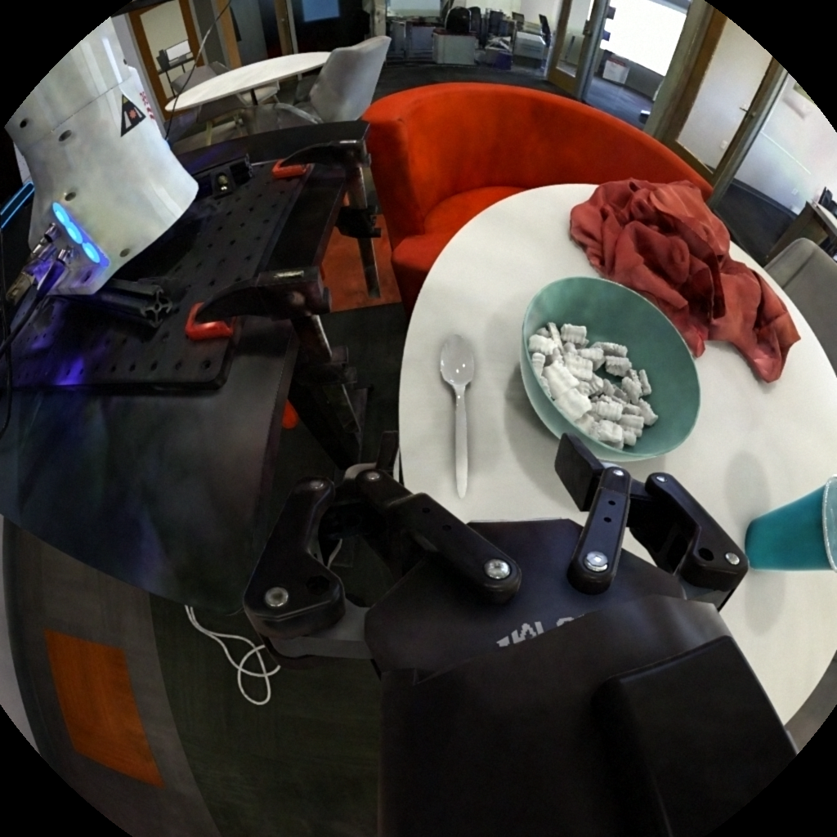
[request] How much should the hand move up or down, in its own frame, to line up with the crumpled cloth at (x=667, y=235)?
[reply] Go 6.2 inches up.
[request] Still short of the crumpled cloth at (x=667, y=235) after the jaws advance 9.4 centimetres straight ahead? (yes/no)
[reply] Yes
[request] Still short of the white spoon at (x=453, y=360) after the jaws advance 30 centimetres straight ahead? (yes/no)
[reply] No
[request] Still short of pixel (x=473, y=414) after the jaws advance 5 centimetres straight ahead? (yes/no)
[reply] Yes
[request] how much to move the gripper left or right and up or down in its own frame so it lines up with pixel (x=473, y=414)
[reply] Move 0.7 inches to the right and 1.4 inches down.
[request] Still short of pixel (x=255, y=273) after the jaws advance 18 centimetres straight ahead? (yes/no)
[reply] No
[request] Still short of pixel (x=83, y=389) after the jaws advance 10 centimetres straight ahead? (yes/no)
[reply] No
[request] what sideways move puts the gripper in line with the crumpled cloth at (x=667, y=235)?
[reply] Something like 10.4 inches to the right.
